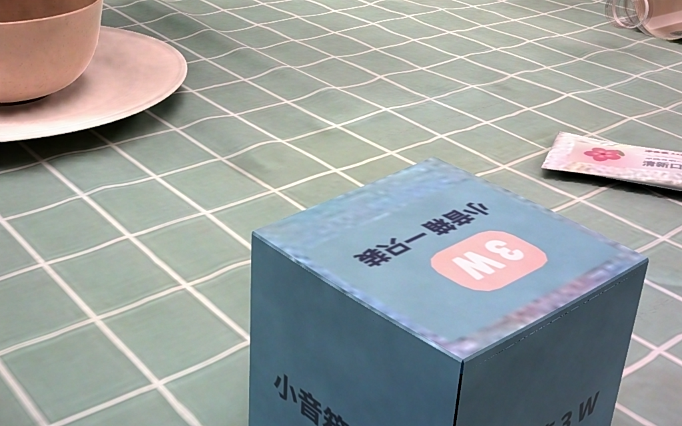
- the point at (75, 417) depth (from camera): 276 mm
- the white toothpaste tube at (585, 159) minus the point at (331, 293) depth: 250 mm
- distance from camera to the point at (338, 275): 203 mm
- the point at (343, 134) depth from viewpoint: 488 mm
- the point at (477, 73) vs the point at (146, 140) closest: The point at (146, 140)
- the point at (493, 343) z distance from camera: 182 mm
